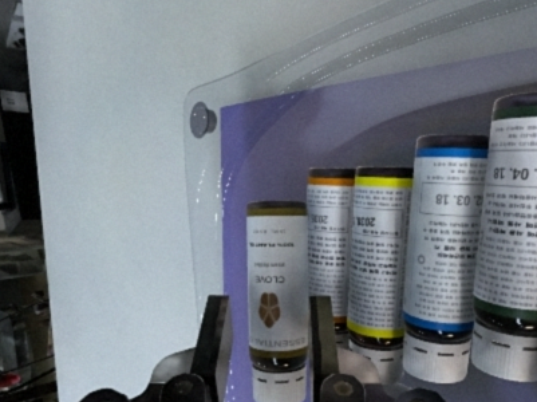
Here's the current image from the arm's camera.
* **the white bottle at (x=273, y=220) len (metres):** 0.063
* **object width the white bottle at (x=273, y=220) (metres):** 0.023
